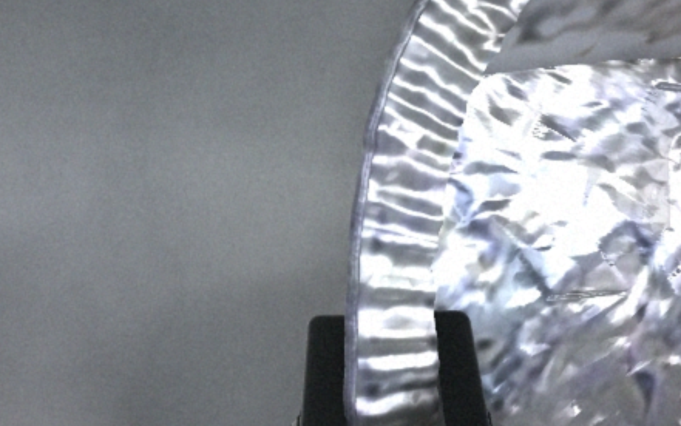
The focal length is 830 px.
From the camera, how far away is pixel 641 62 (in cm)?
16.5

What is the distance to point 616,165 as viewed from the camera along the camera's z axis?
0.17m

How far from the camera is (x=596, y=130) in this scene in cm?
16.4

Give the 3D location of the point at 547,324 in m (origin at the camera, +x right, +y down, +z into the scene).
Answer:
(0.042, 0.023, 0.170)

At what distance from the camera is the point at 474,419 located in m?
0.11

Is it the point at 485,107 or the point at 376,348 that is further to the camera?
the point at 485,107

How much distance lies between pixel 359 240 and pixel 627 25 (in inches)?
2.73

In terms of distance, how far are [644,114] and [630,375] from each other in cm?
5.7

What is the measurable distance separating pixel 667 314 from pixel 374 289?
9.9 centimetres

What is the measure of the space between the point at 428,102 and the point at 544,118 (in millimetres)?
58

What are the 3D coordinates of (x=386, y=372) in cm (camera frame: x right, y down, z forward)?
(0.6, 2.2, 11.4)

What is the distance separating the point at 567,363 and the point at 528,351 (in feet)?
0.04

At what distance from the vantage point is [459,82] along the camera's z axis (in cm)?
11.0

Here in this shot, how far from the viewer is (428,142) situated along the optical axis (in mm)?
110

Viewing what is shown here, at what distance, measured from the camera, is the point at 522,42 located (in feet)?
0.47

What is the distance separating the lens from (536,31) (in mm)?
139

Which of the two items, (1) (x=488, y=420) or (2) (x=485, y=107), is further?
(2) (x=485, y=107)

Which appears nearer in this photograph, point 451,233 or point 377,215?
point 377,215

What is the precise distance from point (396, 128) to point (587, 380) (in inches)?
3.79

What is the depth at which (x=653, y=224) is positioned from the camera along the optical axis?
0.18 m

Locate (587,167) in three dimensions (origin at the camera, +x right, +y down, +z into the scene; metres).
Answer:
(0.050, -0.009, 0.166)
